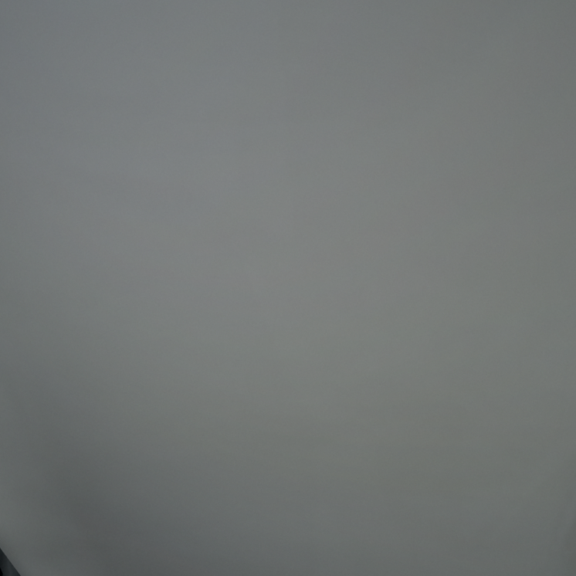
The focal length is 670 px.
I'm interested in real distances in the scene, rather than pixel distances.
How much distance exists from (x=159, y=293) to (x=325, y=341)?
0.011 m

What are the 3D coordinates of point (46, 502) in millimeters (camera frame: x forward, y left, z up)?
(69, 25, -22)

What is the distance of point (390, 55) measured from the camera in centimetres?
2.9

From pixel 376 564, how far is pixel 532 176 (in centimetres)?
4.2

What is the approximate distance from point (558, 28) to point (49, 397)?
1.80 inches

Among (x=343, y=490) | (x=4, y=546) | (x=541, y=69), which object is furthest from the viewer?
(x=4, y=546)

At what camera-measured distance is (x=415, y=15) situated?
0.028 meters

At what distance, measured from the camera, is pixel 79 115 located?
35 millimetres

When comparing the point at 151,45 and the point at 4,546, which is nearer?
the point at 151,45

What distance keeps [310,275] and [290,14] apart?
0.015 metres

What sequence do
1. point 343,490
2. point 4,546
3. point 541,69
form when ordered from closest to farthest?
point 541,69 < point 343,490 < point 4,546

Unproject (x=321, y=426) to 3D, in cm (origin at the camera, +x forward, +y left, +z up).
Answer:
(4.9, -0.2, -1.0)

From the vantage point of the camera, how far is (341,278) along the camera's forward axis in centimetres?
3.8

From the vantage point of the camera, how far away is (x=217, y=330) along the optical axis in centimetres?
4.4

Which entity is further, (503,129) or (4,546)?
(4,546)

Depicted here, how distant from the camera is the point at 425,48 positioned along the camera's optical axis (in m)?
0.028

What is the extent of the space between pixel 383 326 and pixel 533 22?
0.019 metres

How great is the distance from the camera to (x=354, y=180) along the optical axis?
3.4 cm

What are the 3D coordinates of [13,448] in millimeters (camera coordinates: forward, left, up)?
(63, 26, -15)

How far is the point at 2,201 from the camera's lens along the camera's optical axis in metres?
0.041

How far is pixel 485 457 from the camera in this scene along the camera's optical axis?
1.82 inches

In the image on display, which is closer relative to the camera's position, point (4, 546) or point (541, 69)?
point (541, 69)

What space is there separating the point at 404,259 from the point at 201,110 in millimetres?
13
